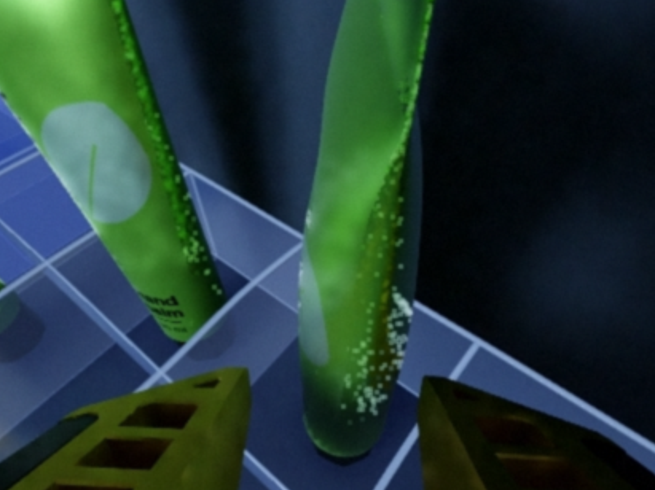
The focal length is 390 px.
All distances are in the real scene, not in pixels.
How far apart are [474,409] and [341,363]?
0.035m

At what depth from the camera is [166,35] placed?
4.66 inches

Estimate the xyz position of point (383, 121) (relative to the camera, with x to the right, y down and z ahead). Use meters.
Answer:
(0.003, -0.007, 0.025)

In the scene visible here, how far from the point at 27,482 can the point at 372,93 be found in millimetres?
60

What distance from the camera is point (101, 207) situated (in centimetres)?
9.7

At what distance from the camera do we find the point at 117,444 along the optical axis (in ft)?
0.187

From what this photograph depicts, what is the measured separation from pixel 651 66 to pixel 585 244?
0.032 meters

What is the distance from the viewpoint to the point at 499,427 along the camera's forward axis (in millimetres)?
69

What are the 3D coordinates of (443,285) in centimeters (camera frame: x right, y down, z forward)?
(3.2, 1.2, 10.9)

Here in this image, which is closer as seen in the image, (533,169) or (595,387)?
(533,169)

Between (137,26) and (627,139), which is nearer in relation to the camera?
(627,139)

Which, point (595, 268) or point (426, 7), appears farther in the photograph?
point (595, 268)

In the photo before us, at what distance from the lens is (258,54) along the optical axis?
0.100 metres

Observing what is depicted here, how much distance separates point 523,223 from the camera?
81 mm

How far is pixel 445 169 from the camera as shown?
8.5 centimetres

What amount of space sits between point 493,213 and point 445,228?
0.013 meters

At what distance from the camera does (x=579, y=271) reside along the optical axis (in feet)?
0.262

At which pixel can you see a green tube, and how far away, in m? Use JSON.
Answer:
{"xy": [380, 260], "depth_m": 0.030}
